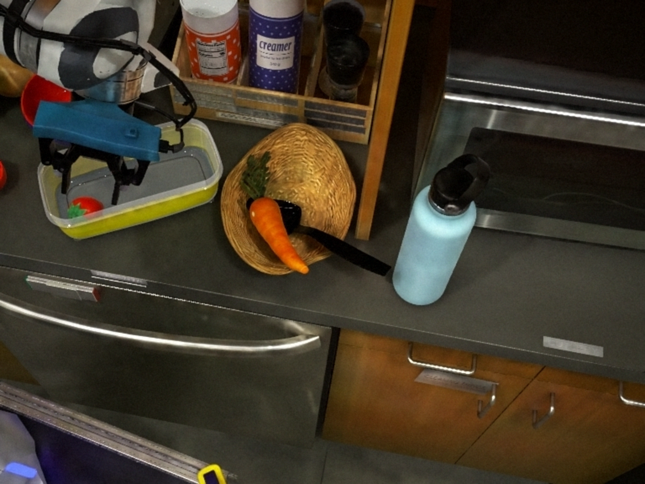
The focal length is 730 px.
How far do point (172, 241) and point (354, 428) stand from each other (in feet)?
2.259

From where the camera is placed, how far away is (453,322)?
38.27 inches

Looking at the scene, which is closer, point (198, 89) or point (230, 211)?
point (230, 211)

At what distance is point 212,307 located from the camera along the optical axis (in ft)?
3.342

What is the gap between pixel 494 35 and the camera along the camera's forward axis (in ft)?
2.753

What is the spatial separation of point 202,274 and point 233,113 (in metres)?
0.257

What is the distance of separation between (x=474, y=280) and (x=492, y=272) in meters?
0.030

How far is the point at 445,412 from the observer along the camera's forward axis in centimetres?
131.5

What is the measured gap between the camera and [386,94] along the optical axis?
758mm

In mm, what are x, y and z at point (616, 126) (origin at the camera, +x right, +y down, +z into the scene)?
(322, -126, 802)

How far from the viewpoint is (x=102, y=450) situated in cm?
87.5

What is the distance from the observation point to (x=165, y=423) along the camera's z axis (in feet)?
5.716

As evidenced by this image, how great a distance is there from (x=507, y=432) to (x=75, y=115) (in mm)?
954

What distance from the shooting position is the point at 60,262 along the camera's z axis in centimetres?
98.8

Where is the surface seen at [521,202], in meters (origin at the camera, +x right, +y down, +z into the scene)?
(0.260, -0.052, 0.954)

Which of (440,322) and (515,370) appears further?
(515,370)

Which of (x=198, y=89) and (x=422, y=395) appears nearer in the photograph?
(x=198, y=89)
